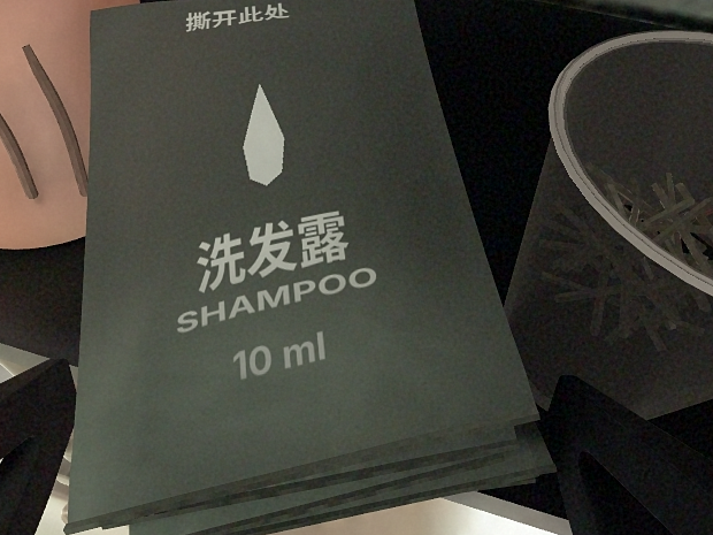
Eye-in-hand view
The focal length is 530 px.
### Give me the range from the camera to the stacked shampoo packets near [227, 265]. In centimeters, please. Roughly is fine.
Somewhere near 8 centimeters.

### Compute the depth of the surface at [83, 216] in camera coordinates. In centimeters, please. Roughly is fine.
Its depth is about 14 centimeters.

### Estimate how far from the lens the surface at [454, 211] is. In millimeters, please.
I'd say 81 millimeters.

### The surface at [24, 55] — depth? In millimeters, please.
103 millimeters, roughly.

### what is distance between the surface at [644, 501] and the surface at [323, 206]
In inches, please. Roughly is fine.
Somewhere around 3 inches.

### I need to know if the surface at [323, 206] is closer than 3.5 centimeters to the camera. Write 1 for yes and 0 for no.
0

